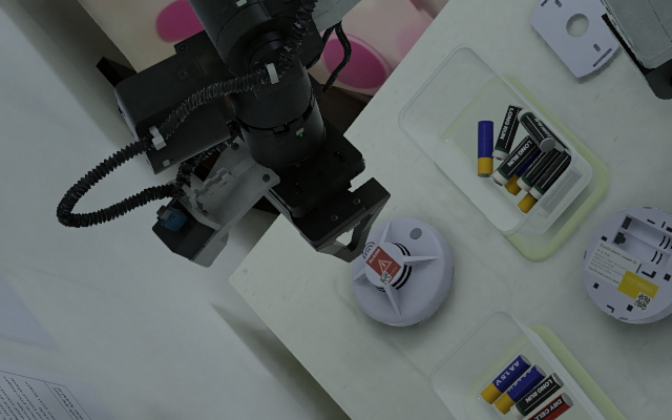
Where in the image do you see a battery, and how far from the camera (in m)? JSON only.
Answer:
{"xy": [504, 177], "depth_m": 1.860}

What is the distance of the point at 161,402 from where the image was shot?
1.720 metres

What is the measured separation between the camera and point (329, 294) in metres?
1.964

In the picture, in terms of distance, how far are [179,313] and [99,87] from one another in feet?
1.943

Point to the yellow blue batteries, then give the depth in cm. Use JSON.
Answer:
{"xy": [519, 385], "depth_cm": 181.6}

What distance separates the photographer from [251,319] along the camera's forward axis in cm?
209.6

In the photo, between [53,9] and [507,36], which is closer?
[507,36]

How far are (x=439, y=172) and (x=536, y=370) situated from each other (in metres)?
0.220

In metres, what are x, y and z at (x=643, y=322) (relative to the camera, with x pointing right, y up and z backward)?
(0.252, -0.093, -1.757)

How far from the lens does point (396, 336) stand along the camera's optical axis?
6.284ft

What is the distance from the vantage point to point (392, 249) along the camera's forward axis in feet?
6.186

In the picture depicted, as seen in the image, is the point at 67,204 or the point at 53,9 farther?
the point at 53,9

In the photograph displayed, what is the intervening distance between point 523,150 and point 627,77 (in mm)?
110

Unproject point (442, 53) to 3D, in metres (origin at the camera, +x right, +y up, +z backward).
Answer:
(0.098, 0.144, -1.957)

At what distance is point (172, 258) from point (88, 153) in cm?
18.4

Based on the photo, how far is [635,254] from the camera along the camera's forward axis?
177.6cm

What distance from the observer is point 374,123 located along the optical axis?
1980mm

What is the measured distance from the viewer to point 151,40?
2268 millimetres

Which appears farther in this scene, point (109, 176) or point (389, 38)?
point (389, 38)
